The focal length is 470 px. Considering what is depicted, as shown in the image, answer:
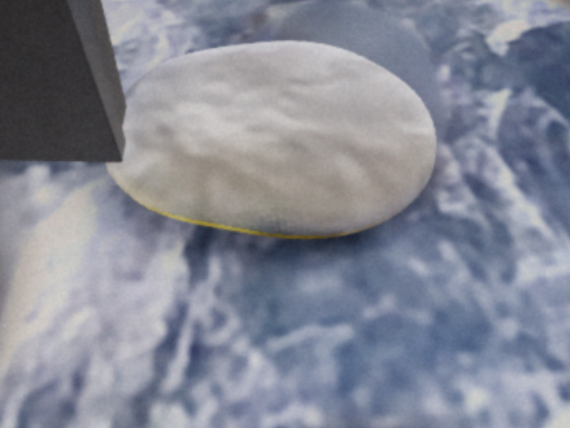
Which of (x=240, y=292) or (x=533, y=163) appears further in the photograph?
(x=533, y=163)

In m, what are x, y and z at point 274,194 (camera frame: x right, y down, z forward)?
(-0.003, -0.005, 0.122)

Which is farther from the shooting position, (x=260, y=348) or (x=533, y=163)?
(x=533, y=163)

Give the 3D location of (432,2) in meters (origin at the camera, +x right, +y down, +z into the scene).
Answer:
(0.064, -0.093, 0.203)

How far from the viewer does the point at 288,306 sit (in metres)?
0.126

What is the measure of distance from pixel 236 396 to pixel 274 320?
0.020 meters

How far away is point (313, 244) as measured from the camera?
0.136 metres

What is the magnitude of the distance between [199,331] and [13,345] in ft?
0.146

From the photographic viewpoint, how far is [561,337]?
0.413 ft

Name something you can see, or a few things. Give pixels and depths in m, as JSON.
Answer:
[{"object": "white dough", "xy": [217, 123], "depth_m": 0.130}]

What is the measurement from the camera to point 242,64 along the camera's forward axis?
5.67 inches

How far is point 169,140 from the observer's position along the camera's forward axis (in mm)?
127

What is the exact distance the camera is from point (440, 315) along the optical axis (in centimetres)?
12.7

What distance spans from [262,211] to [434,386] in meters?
0.058

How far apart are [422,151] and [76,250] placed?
0.100 meters

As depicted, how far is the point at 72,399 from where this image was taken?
0.109 meters

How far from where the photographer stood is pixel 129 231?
13.4 centimetres

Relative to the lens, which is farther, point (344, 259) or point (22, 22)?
point (344, 259)
